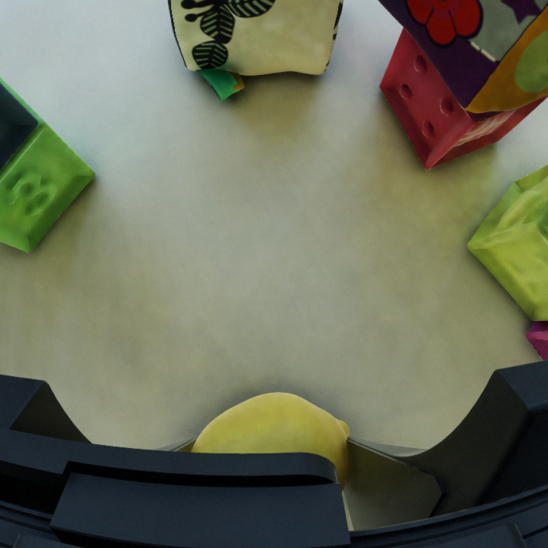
<question>What's the distance between the yellow green block at 543,225 and point 508,269? A rough figure will do.</question>
<answer>approximately 5cm</answer>
<question>Identify whichever of point 145,320 and the yellow green block at 543,225 lies farther from the camera.</question>
<answer>point 145,320</answer>
<question>distance point 545,308 and point 340,109
A rough figure will do.</question>
<answer>approximately 15cm</answer>
